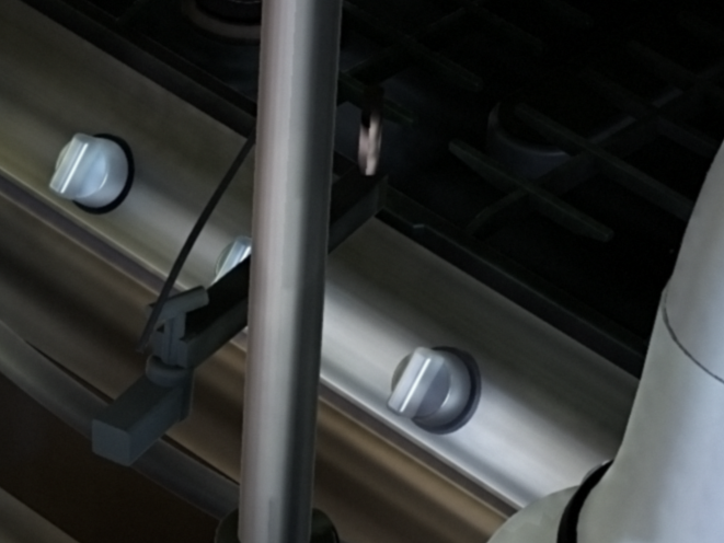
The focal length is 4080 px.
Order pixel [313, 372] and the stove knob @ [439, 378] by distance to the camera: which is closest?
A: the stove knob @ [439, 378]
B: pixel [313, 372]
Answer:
B
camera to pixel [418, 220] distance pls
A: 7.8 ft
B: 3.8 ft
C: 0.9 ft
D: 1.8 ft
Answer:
A
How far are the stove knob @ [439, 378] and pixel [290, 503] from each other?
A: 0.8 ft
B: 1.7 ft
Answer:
B
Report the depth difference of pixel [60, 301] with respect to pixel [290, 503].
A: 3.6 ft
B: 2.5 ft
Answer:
B
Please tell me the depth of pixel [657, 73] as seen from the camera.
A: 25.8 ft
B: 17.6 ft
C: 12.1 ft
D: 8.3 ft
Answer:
D
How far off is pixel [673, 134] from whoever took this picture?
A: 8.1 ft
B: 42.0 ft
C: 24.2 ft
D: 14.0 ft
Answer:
A
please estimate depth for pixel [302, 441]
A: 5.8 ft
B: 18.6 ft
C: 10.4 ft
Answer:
A
